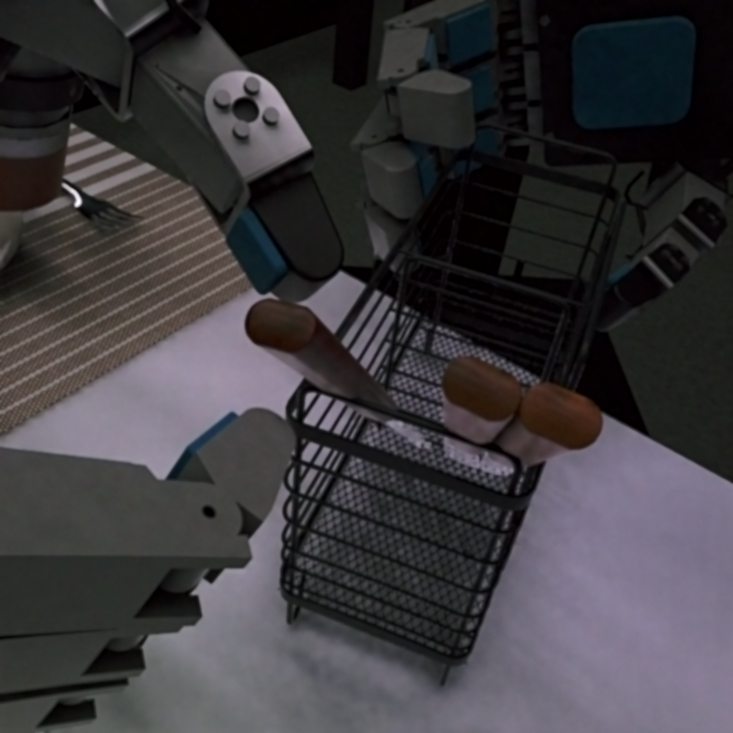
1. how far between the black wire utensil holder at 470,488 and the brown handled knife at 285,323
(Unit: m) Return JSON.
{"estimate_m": 0.084}
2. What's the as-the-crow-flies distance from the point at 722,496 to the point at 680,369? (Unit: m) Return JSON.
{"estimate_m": 1.259}
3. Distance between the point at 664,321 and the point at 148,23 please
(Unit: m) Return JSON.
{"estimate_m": 1.673}
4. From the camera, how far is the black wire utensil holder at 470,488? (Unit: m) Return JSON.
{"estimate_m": 0.223}
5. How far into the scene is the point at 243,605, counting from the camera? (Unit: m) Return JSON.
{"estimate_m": 0.329}
